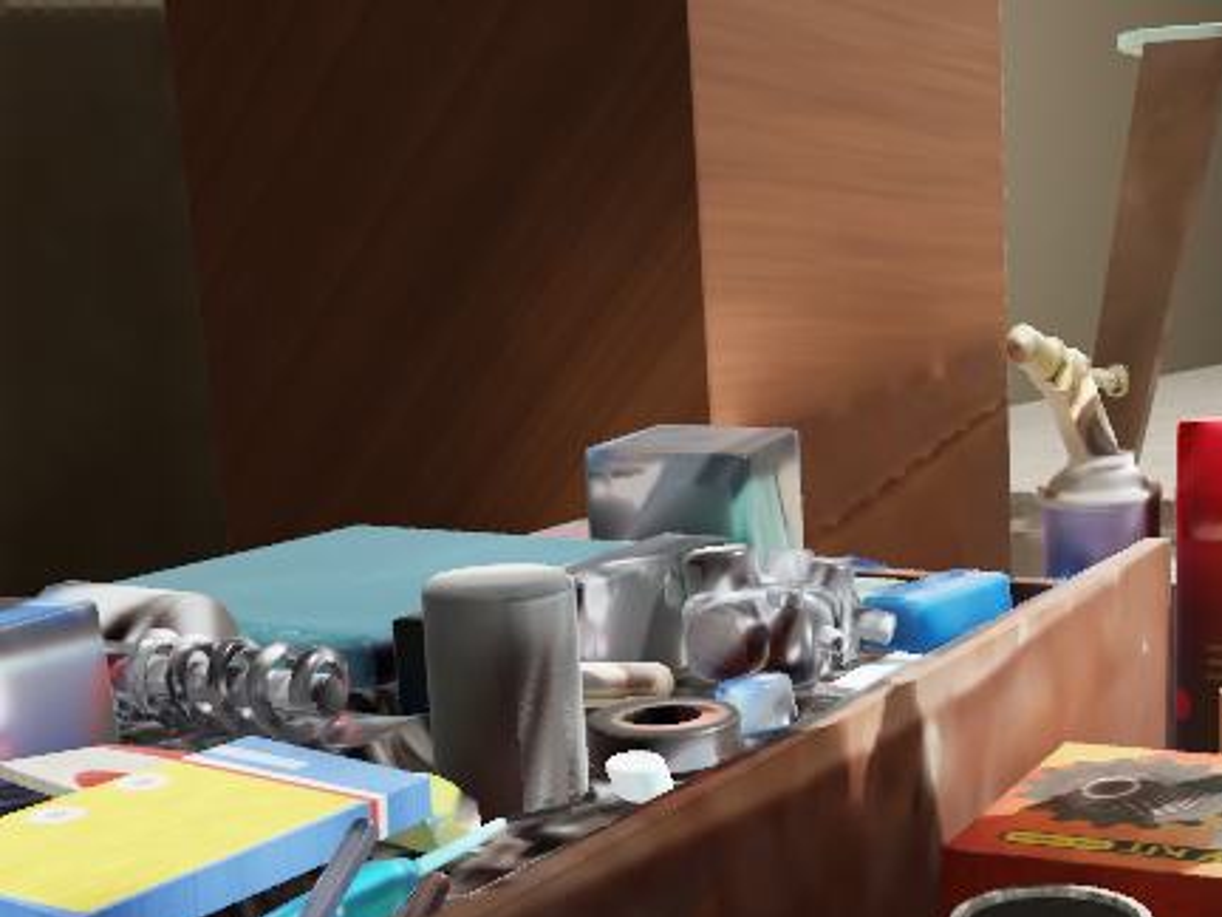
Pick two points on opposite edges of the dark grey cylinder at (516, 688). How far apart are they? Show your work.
Physical size ≈ 8.9 cm
Opposite edges: (421, 596), (585, 755)
Size in pixels = sqrt((585 - 421)^2 + (755 - 596)^2) = 228 px
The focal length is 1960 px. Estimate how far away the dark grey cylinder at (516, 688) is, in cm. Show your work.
Distance = focal length * physical size / size in pixels = 1960 * 8.9 / 228 = 76.5 cm
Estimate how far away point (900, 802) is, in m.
0.77
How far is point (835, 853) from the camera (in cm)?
72.6
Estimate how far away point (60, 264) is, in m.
1.77
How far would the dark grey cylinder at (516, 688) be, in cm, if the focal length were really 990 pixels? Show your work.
Distance = focal length * physical size / size in pixels = 990 * 8.9 / 228 = 38.6 cm
